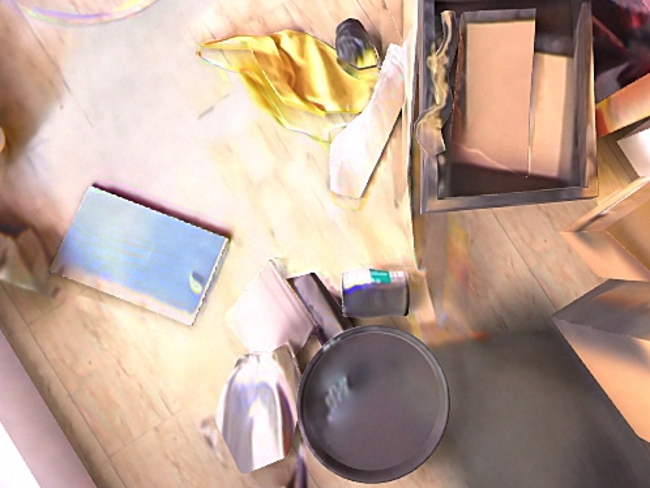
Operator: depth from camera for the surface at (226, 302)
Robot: About 1.52 metres
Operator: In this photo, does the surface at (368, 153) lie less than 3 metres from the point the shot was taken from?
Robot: Yes
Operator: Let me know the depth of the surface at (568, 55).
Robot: About 1.39 metres
